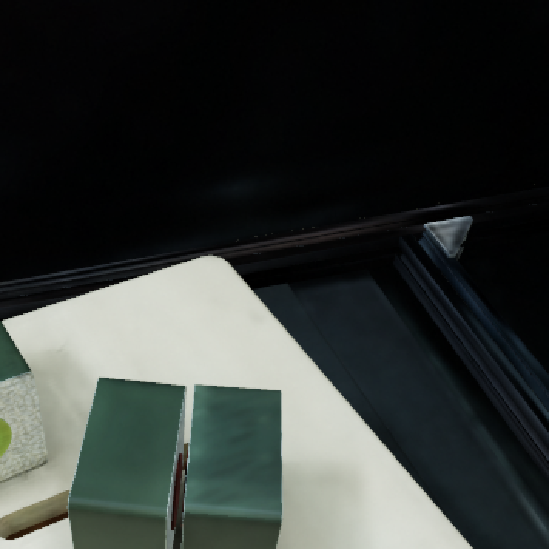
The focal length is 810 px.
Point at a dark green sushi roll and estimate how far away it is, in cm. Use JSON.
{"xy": [216, 509], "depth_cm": 16.6}
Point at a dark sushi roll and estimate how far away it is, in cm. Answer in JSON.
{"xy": [127, 420], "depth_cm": 18.1}
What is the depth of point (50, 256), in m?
0.420
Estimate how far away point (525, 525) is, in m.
0.337
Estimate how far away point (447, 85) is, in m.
0.404
